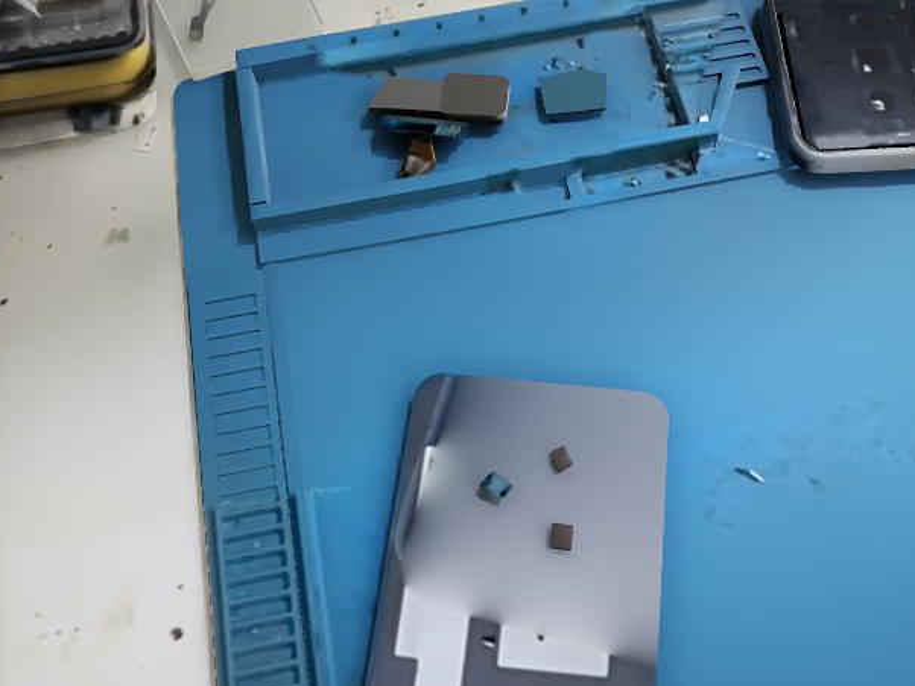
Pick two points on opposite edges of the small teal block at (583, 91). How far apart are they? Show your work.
Actual size: about 2.2 cm
Opposite edges: (541, 95), (606, 89)
Apparent size = sqrt((606 - 541)^2 + (95 - 89)^2) = 65 px
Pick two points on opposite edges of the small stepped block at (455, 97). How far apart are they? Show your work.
Actual size: about 4.3 cm
Opposite edges: (377, 93), (509, 101)
Apparent size = sqrt((509 - 377)^2 + (101 - 93)^2) = 132 px
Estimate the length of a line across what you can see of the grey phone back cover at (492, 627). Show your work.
Actual size: about 7.2 cm
Opposite edges: (375, 623), (658, 635)
Apparent size = sqrt((658 - 375)^2 + (635 - 623)^2) = 283 px
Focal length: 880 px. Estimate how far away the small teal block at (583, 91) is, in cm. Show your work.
Distance from the camera = focal length * actual size / apparent size = 880 * 2.2 / 65 = 29.8 cm
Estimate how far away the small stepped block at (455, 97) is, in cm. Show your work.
Distance from the camera = focal length * actual size / apparent size = 880 * 4.3 / 132 = 28.7 cm
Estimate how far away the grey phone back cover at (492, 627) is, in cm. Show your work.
Distance from the camera = focal length * actual size / apparent size = 880 * 7.2 / 283 = 22.4 cm
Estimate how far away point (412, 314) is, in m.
0.266
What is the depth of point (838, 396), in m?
0.254
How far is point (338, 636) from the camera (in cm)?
23.0
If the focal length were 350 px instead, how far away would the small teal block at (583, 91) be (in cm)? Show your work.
Distance from the camera = focal length * actual size / apparent size = 350 * 2.2 / 65 = 11.8 cm
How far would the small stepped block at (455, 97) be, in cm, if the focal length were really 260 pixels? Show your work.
Distance from the camera = focal length * actual size / apparent size = 260 * 4.3 / 132 = 8.5 cm
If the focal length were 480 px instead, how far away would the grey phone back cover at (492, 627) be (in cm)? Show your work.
Distance from the camera = focal length * actual size / apparent size = 480 * 7.2 / 283 = 12.2 cm
